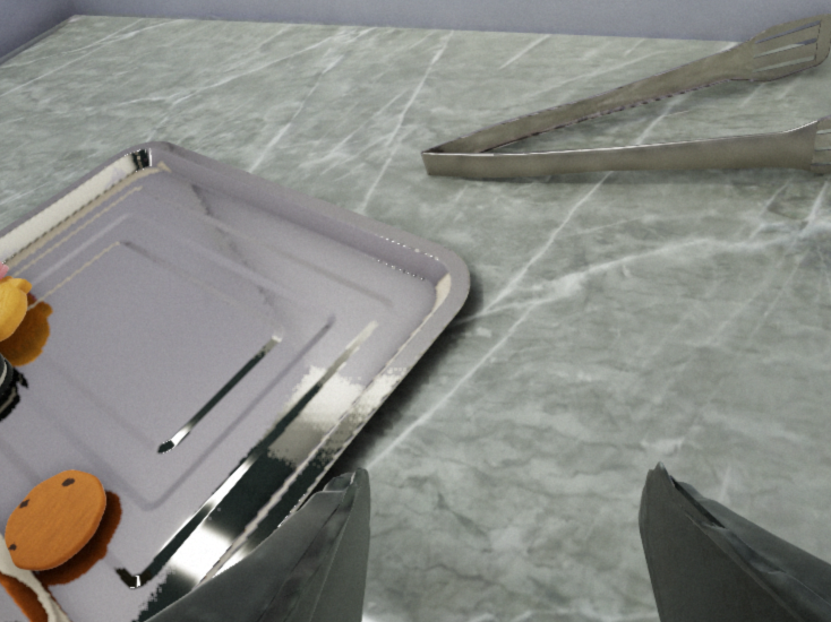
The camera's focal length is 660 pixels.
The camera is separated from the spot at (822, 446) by 26.9 cm.
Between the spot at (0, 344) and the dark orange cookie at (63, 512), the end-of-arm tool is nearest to the dark orange cookie at (63, 512).
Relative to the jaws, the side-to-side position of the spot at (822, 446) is 14.3 cm right.
